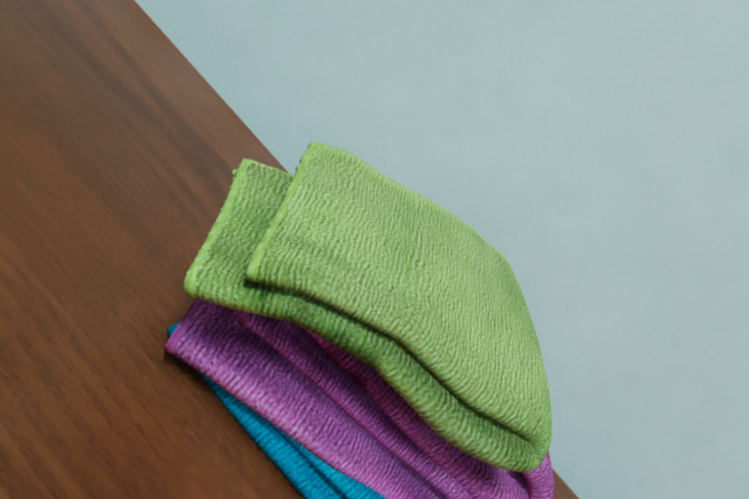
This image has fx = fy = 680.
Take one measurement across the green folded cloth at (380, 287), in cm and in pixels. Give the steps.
True size ≈ 15.2 cm
Endpoints: (225, 199), (547, 382)
Apparent size = √((547 - 225)² + (382 - 199)²) = 370 px
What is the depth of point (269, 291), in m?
0.242
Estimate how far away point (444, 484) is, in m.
0.304
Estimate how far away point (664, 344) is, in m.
0.485
